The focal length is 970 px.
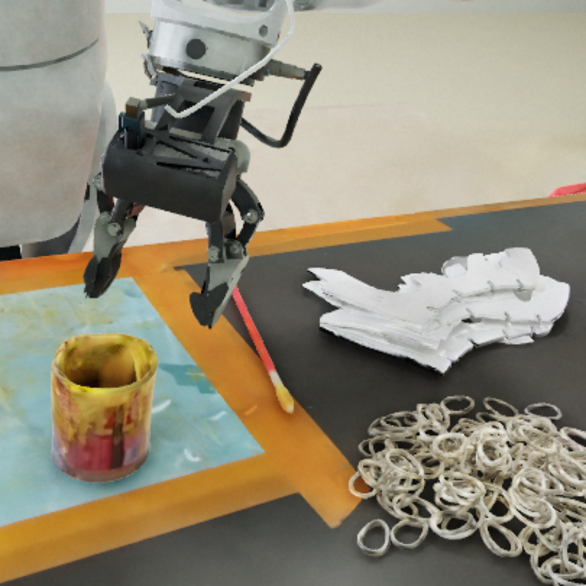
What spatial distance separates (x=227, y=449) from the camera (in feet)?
2.245

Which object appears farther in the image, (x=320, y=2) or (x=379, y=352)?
(x=379, y=352)

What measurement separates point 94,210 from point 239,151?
0.460 m

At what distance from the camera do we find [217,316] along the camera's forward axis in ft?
2.086

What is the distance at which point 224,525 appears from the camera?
622mm

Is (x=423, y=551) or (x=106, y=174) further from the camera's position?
(x=423, y=551)

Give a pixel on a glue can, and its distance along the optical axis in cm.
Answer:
[106,378], 67.5 cm

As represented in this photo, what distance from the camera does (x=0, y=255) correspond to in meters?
1.255

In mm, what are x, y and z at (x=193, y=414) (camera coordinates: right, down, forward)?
(-72, 87, 711)

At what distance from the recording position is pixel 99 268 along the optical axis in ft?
2.070

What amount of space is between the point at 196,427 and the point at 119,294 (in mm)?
184

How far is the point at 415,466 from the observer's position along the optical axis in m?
0.675

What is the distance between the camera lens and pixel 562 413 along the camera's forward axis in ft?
2.539

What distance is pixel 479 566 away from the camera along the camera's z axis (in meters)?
0.622

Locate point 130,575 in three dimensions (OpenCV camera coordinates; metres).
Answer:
(-0.094, 0.162, 0.579)

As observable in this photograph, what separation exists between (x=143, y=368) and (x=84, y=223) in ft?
1.374

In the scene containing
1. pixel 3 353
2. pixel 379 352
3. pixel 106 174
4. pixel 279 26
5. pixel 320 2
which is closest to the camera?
pixel 106 174

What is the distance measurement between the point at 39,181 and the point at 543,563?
549 millimetres
